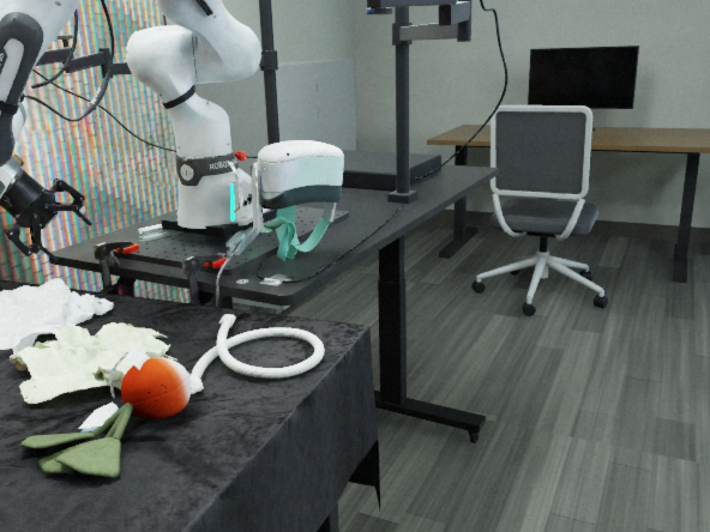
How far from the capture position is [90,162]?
8.167ft

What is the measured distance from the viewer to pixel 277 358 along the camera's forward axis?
95.9 cm

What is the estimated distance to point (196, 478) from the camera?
2.287 ft

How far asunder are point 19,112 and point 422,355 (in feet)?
6.97

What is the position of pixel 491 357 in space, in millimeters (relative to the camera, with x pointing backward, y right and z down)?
(-2916, 573, 387)

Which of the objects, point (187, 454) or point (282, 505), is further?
point (282, 505)

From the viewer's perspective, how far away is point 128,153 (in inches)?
105.83

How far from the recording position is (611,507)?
1.98m

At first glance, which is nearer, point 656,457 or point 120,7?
point 656,457

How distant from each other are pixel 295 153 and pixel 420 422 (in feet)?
4.84

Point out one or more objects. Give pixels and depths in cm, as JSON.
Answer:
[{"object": "headset", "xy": [282, 181], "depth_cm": 122.0}, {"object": "white cloth", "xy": [56, 308], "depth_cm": 106.9}, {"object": "white rope", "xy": [257, 373], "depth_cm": 89.2}, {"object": "plush toy", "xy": [152, 380], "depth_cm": 77.5}]

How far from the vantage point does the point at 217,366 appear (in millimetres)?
942

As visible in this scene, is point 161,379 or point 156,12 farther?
point 156,12

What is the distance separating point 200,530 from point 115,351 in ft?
1.36

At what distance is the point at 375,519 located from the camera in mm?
1949

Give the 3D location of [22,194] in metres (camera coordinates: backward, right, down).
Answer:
(-1.193, -0.587, -0.126)

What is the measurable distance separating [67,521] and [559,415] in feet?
6.89

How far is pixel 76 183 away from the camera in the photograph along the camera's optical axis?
7.970ft
